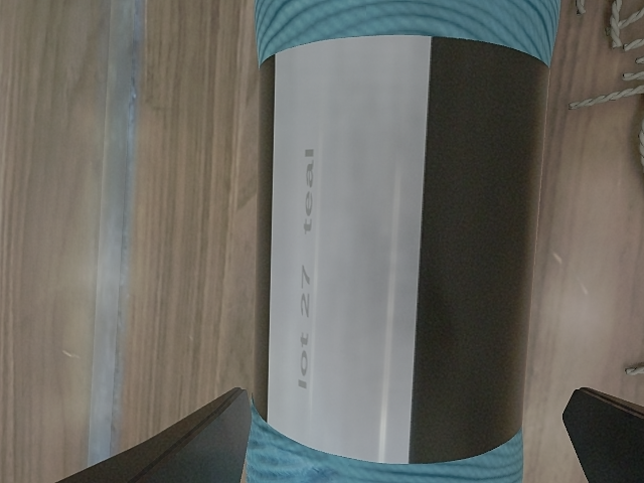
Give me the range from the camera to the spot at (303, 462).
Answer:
about 5.7 in
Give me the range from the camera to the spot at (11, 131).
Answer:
about 11.9 in
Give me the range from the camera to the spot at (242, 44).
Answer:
about 9.7 in
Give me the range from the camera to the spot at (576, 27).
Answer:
about 7.6 in
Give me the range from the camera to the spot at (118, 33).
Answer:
about 10.6 in
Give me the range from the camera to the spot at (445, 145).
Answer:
about 5.0 in
